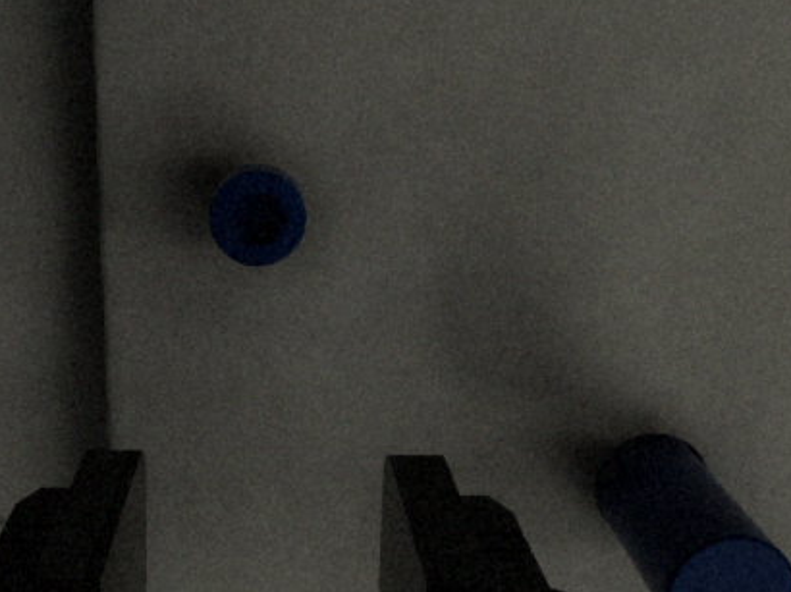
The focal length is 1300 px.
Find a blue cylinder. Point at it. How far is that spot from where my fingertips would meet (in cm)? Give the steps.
Where the fingertips would meet: at (263, 548), depth ≈ 15.5 cm
Blue cylinder: at (709, 535), depth ≈ 16.0 cm
Forward = object depth - fingertip depth = 16.0 - 15.5 = 0.5 cm
Right of the fingertips ≈ 5.5 cm
Down from the fingertips ≈ -0.1 cm
Straight-line distance = sqrt(forward^2 + right^2 + down^2) = sqrt(0.5^2 + 5.5^2 + (-0.1)^2) = 5.5 cm
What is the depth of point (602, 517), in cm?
19.6
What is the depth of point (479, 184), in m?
0.18
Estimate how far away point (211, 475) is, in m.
0.20
